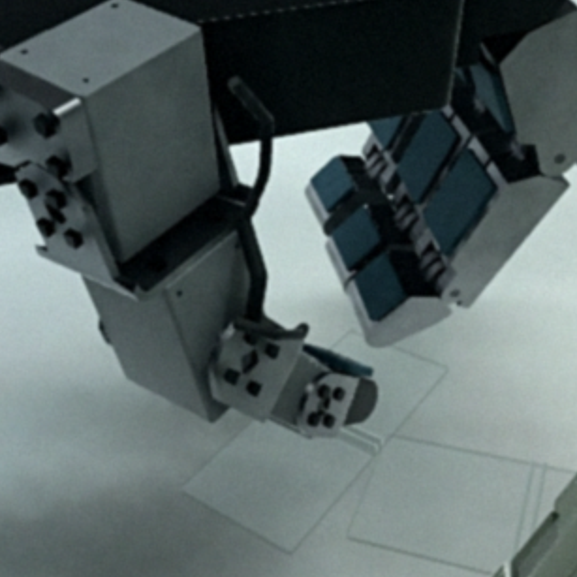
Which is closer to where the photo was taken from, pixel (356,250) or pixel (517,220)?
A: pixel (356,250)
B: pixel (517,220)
B
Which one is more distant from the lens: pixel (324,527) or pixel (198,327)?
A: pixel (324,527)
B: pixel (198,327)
A
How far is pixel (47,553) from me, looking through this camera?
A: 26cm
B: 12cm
A
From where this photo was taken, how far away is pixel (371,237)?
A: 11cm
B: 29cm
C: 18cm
B
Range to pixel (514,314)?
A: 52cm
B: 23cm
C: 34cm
C
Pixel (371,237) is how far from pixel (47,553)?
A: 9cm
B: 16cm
B
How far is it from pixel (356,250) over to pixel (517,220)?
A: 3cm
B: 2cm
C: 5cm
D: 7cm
D
